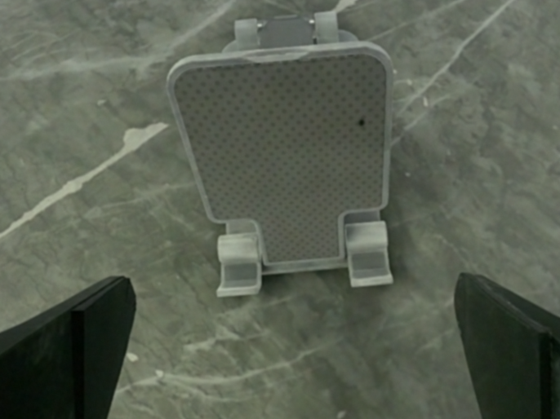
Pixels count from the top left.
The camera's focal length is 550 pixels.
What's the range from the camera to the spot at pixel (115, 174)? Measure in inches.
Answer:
9.9 inches
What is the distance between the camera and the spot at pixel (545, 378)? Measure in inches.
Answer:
3.8 inches
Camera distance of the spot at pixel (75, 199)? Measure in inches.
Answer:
9.8 inches
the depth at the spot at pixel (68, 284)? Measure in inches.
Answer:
9.4 inches
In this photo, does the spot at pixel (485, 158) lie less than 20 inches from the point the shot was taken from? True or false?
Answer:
True
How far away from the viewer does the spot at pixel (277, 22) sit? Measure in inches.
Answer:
9.1 inches
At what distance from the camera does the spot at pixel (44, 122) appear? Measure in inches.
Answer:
10.3 inches
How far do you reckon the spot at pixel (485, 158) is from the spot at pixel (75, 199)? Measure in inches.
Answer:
7.2 inches
